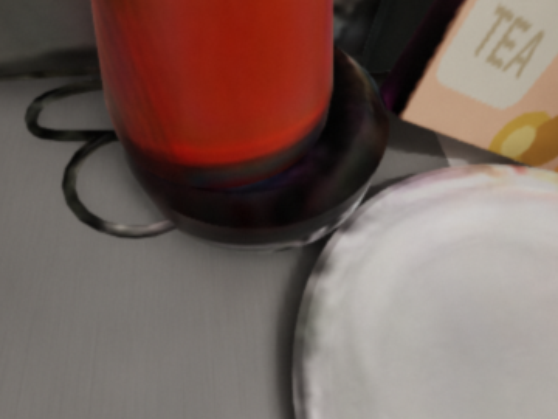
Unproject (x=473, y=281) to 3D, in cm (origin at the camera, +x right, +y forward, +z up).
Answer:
(10.2, 17.7, -4.1)

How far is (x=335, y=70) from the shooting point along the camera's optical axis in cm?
18.2

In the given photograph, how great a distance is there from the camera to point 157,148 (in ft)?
0.392

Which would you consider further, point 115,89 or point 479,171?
point 479,171

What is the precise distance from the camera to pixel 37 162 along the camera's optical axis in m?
0.183

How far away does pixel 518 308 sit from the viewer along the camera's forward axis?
0.568 feet

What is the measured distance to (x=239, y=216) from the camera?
139 millimetres

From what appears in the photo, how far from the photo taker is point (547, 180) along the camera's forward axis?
0.640ft

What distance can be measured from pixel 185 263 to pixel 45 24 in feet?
0.616

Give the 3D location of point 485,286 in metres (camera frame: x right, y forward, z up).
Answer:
(0.108, 0.177, -0.044)

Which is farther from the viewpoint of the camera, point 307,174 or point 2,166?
point 2,166

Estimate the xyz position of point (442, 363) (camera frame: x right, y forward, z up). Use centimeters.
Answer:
(7.7, 15.3, -7.7)

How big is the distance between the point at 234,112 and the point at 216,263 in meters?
0.089

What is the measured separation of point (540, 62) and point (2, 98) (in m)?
0.343

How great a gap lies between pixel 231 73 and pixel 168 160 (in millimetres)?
45

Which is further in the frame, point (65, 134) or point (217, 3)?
point (65, 134)

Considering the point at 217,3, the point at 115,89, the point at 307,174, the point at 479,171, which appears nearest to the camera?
the point at 217,3

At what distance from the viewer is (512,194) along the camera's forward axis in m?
0.192

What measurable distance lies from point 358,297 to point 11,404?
17.9 cm

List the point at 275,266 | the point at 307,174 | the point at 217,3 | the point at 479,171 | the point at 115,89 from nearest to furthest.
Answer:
the point at 217,3 → the point at 115,89 → the point at 307,174 → the point at 275,266 → the point at 479,171

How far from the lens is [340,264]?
156mm

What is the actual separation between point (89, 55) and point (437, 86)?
231mm

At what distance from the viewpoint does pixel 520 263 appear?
187 mm
